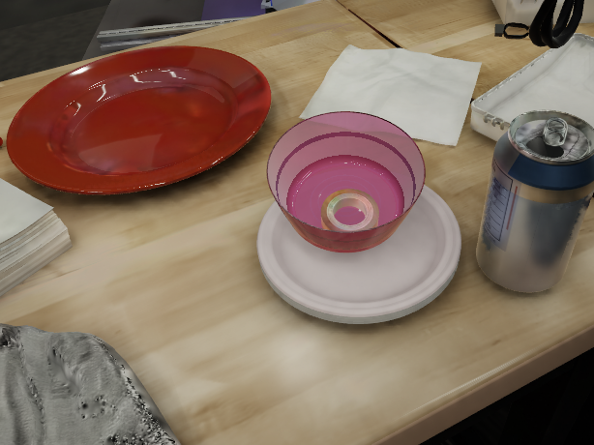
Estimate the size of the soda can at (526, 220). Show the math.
Real size ≈ 12.8 cm
Edge pixels: (505, 287), (563, 112)
Apparent size = √((563 - 505)² + (287 - 112)²) = 184 px
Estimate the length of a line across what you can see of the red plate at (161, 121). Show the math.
Real size ≈ 25.6 cm
Edge pixels: (7, 153), (269, 87)
Apparent size = √((269 - 7)² + (153 - 87)²) = 270 px
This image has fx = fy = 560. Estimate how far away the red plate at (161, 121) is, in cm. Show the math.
Depth = focal length · real size / apparent size = 560 · 25.6 / 270 = 53.1 cm
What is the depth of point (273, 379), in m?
0.371
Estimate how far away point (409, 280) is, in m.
0.411
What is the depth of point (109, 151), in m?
0.556
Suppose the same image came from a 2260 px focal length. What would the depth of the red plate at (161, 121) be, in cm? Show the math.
Depth = focal length · real size / apparent size = 2260 · 25.6 / 270 = 214.3 cm
